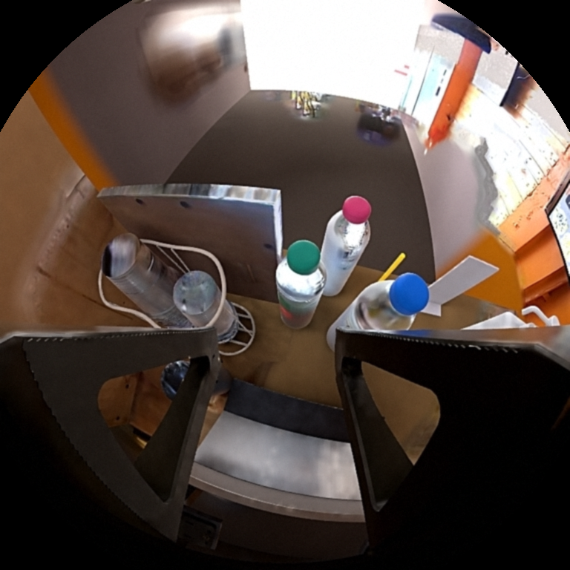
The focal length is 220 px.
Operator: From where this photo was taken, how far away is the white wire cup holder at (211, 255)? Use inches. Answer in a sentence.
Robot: From the viewpoint of this photo, the white wire cup holder at (211, 255) is 7.9 in away.
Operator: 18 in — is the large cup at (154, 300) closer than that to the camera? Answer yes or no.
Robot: yes
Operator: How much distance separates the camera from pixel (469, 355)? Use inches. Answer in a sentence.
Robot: Measured from the camera, pixel (469, 355) is 0.7 in away.
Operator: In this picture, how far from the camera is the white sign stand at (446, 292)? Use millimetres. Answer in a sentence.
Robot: The camera sees the white sign stand at (446, 292) at a depth of 298 mm.
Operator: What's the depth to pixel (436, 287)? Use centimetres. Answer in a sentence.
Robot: Pixel (436, 287) is at a depth of 29.6 cm.
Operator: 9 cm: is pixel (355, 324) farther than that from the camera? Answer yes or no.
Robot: yes
